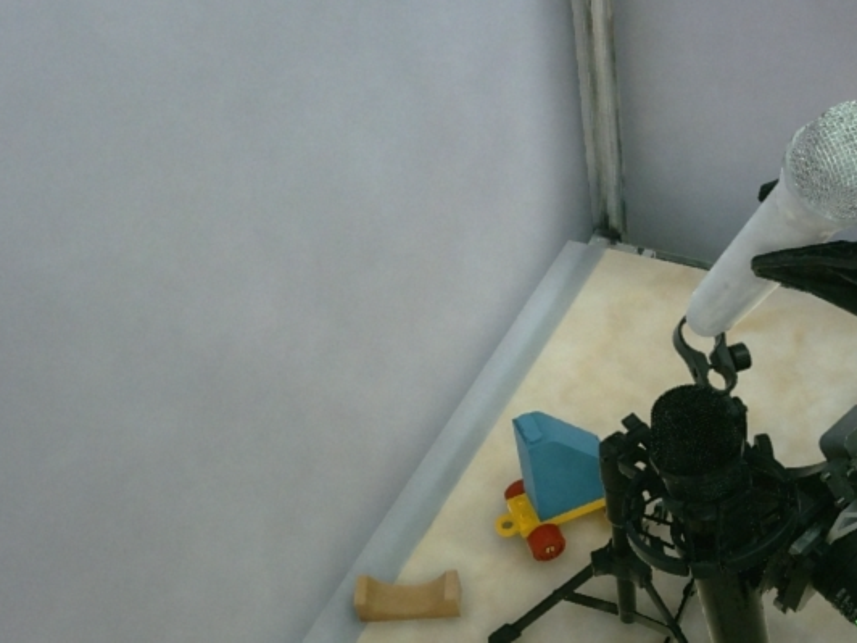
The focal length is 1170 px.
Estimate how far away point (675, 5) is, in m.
1.010
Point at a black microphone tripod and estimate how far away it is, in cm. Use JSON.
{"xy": [619, 485], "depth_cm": 72.0}
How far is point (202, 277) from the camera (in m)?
0.671
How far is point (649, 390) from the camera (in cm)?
100.5
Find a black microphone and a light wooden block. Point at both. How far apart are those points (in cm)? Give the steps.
Black microphone: pixel (695, 432), depth ≈ 60.1 cm
Light wooden block: pixel (372, 593), depth ≈ 86.6 cm
Offset across the image ≈ 24.6 cm
Depth offset = 86.6 - 60.1 = 26.5 cm
Total distance = √(offset across the image² + depth offset²) = √(24.6² + 26.5²) = 36.2 cm
